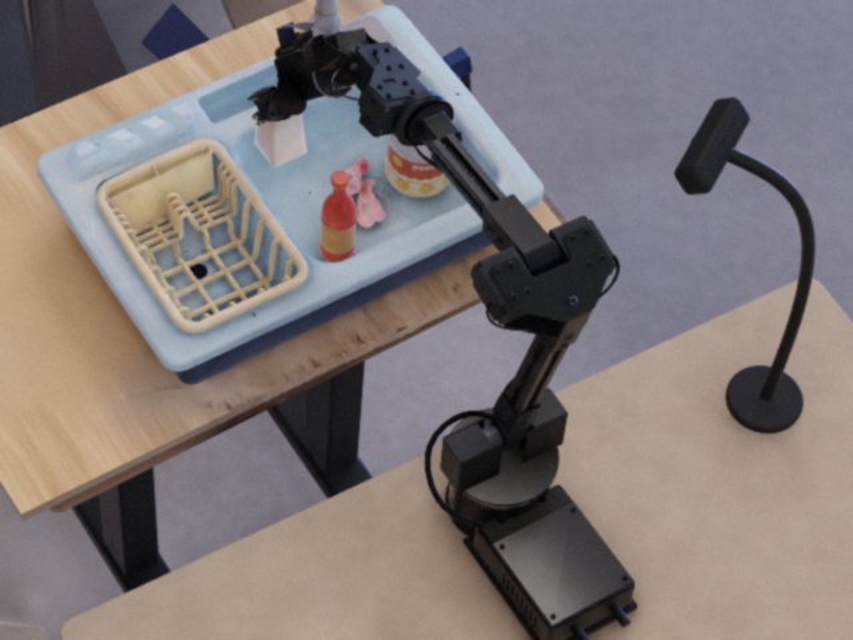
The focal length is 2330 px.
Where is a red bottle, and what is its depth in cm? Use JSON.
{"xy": [336, 210], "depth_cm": 208.8}
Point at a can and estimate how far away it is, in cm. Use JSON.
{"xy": [400, 179], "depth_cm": 218.6}
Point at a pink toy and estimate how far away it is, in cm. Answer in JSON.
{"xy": [368, 210], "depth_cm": 216.6}
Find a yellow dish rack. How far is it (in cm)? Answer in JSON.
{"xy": [139, 195], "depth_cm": 211.4}
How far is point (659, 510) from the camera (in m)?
2.09
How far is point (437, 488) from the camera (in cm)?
208.6
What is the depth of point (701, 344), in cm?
219.4
